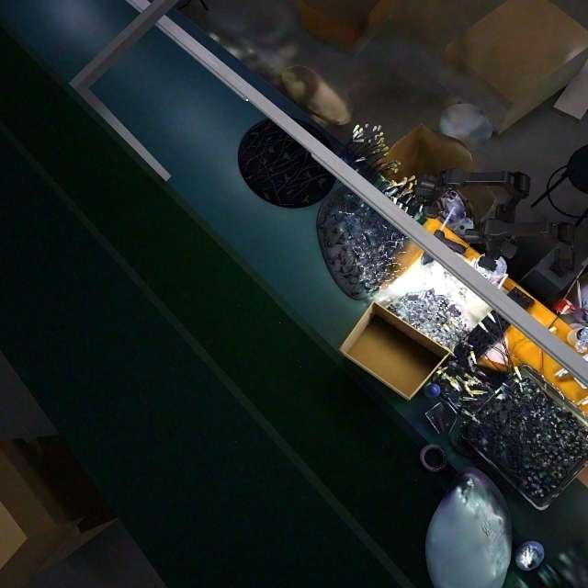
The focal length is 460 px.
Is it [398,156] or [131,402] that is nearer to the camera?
[131,402]

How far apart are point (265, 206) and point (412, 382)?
43.43 inches

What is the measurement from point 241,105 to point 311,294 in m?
1.12

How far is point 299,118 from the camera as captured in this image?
2396 mm

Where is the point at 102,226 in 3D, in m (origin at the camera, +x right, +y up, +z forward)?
(-1.026, 0.362, 2.477)

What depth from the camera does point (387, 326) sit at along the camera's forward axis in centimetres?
206.5

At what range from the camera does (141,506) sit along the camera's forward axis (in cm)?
209.8

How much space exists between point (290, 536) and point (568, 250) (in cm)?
159.5

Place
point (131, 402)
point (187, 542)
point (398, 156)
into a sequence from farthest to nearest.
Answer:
point (398, 156) > point (131, 402) > point (187, 542)

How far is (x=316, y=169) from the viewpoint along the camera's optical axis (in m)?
2.28

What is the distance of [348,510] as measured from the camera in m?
1.93

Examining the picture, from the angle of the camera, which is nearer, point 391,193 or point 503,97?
point 391,193

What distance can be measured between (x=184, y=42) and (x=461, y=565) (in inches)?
88.13

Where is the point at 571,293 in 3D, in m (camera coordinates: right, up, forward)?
(1.437, 0.002, 2.391)

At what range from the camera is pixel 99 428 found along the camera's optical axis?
2221 millimetres

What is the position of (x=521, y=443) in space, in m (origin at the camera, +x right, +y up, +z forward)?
(0.878, -0.577, 1.786)

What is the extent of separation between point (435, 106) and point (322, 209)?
1.46m

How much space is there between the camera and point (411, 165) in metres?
2.83

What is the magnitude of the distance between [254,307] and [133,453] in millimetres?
882

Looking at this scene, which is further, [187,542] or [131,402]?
[131,402]

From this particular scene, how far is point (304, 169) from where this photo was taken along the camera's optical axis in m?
2.28

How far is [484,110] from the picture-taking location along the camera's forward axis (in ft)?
9.55

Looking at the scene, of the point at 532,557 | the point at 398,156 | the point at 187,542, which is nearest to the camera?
the point at 532,557
